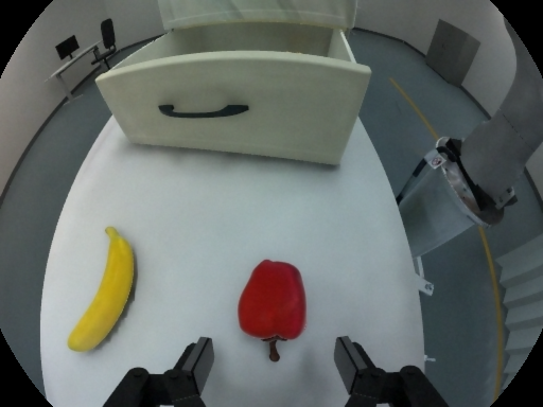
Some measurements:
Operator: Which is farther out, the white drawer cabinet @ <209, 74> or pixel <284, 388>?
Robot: the white drawer cabinet @ <209, 74>
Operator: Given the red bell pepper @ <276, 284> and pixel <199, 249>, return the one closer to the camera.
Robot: the red bell pepper @ <276, 284>
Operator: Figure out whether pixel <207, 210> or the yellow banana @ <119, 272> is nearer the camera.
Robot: the yellow banana @ <119, 272>
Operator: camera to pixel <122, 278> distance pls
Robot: roughly 183 mm
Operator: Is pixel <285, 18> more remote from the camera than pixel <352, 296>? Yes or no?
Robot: yes
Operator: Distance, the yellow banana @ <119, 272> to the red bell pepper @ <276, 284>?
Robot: roughly 180 mm
